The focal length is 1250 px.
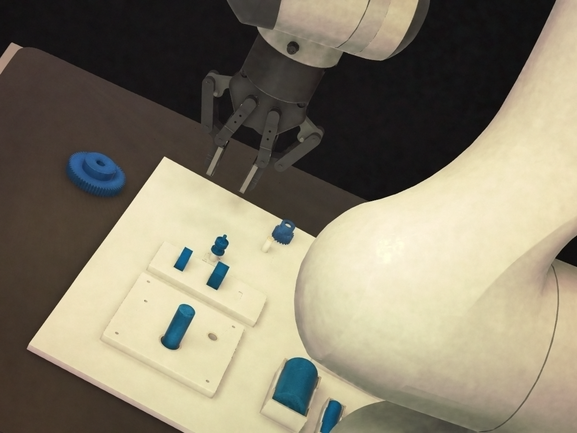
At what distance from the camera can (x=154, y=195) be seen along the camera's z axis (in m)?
1.310

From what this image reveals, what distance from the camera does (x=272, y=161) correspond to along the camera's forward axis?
1279mm

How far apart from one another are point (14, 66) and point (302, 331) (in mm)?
807

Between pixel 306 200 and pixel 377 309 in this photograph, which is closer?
pixel 377 309

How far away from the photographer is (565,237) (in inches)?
26.13

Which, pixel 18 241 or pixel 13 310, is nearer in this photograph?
pixel 13 310

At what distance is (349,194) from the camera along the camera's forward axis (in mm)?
1513

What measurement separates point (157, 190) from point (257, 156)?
0.113 metres

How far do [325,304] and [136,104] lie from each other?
2.710 feet

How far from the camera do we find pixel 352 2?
1.051 meters

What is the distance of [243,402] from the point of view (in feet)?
3.647

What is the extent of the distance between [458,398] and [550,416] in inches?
2.10

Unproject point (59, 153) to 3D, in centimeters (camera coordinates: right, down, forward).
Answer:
(-23.9, -6.6, 130.5)

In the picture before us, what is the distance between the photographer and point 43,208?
121.7 cm

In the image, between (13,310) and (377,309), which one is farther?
(13,310)

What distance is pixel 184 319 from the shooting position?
109.4 cm

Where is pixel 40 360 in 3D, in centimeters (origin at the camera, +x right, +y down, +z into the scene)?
(-20.8, 12.0, 104.9)
